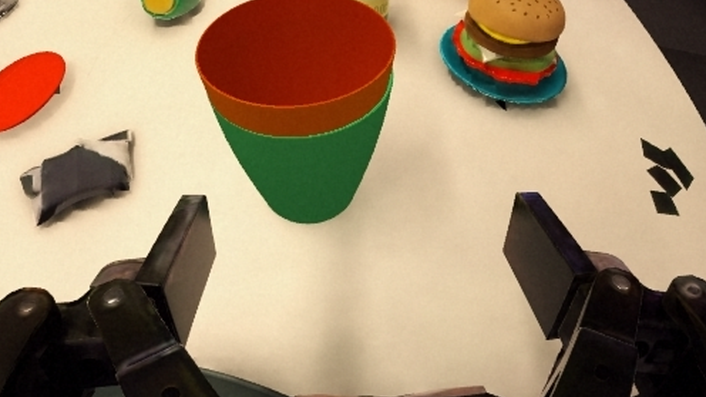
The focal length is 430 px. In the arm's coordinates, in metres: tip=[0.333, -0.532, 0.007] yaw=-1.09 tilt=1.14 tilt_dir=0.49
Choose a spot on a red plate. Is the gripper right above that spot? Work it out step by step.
Red plate: at (33, 80)
Where the gripper would land: (351, 298)
Offset right in the image ≈ -0.259 m
Offset up in the image ≈ 0.165 m
Image right, in the arm's axes = (cos(yaw), sin(yaw)) = (cos(-1.09), sin(-1.09)) = (0.462, -0.887)
Image up, in the arm's axes = (-sin(yaw), cos(yaw)) = (0.887, 0.462)
Move = offset right · image right + offset up · image up = -0.259 · (0.462, -0.887) + 0.165 · (0.887, 0.462) = (0.027, 0.306) m
New position = tip + move = (0.333, -0.532) + (0.027, 0.306) = (0.360, -0.226) m
Length of the move = √(0.027² + 0.306²) = 0.307 m
Lined up (within 0.02 m)? 0.307 ≥ 0.02, so no
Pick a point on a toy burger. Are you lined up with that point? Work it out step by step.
Toy burger: at (515, 49)
Where the gripper would land: (351, 298)
Offset right in the image ≈ 0.109 m
Offset up in the image ≈ 0.142 m
Image right, in the arm's axes = (cos(yaw), sin(yaw)) = (cos(-1.09), sin(-1.09)) = (0.462, -0.887)
Image up, in the arm's axes = (-sin(yaw), cos(yaw)) = (0.887, 0.462)
Move = offset right · image right + offset up · image up = 0.109 · (0.462, -0.887) + 0.142 · (0.887, 0.462) = (0.176, -0.031) m
New position = tip + move = (0.333, -0.532) + (0.176, -0.031) = (0.509, -0.563) m
Length of the move = √(0.176² + (-0.031)²) = 0.179 m
Lined up (within 0.02 m)? 0.179 ≥ 0.02, so no
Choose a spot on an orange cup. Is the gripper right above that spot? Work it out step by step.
Orange cup: at (316, 56)
Where the gripper would land: (351, 298)
Offset right in the image ≈ -0.016 m
Offset up in the image ≈ 0.099 m
Image right, in the arm's axes = (cos(yaw), sin(yaw)) = (cos(-1.09), sin(-1.09)) = (0.462, -0.887)
Image up, in the arm's axes = (-sin(yaw), cos(yaw)) = (0.887, 0.462)
Move = offset right · image right + offset up · image up = -0.016 · (0.462, -0.887) + 0.099 · (0.887, 0.462) = (0.080, 0.060) m
New position = tip + move = (0.333, -0.532) + (0.080, 0.060) = (0.413, -0.472) m
Length of the move = √(0.080² + 0.060²) = 0.100 m
Lined up (within 0.02 m)? 0.100 ≥ 0.02, so no
